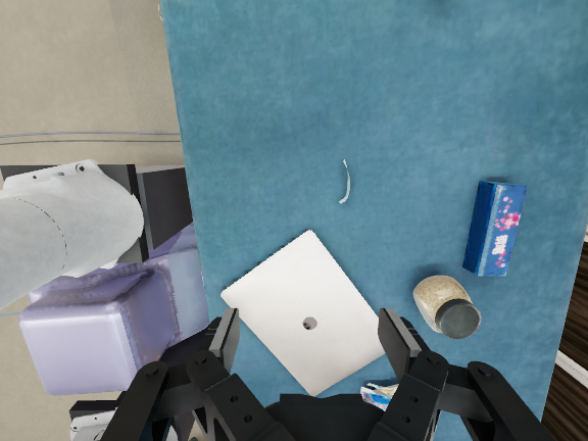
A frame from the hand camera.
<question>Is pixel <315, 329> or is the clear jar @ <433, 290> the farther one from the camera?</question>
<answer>pixel <315, 329></answer>
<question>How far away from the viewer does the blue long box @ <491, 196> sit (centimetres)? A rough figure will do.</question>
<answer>43</answer>
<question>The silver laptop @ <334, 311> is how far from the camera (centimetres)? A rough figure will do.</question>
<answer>50</answer>
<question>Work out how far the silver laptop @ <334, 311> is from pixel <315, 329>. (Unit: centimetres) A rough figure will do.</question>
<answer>5</answer>
